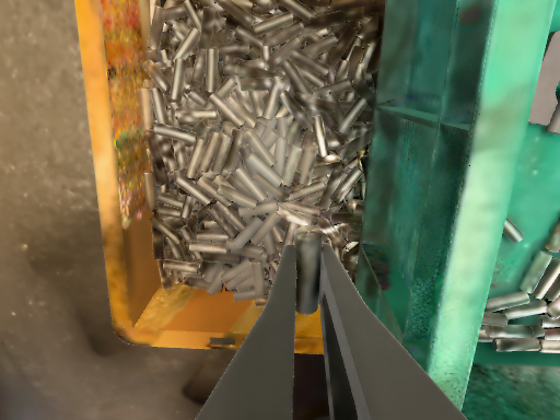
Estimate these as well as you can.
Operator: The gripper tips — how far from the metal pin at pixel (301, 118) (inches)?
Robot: Estimated at 7.2 in.
